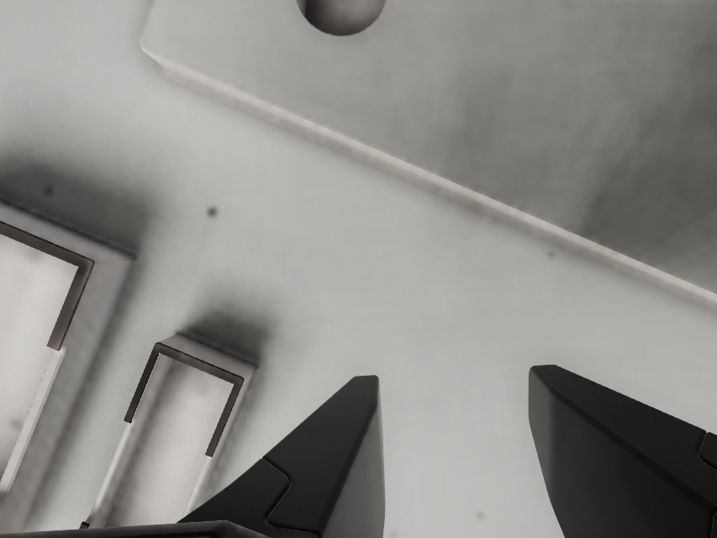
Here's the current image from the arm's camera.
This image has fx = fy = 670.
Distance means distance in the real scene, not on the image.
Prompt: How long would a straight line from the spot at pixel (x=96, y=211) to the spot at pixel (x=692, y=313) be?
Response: 13 cm.

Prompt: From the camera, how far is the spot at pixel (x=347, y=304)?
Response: 14 cm.

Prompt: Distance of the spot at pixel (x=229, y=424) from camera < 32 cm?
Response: Yes.

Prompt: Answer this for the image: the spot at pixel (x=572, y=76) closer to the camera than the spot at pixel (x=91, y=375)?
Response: Yes.

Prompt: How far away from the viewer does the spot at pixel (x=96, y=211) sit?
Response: 14 cm.

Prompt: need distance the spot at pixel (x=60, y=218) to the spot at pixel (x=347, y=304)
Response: 6 cm.

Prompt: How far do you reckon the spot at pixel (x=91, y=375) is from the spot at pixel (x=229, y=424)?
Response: 3 cm.

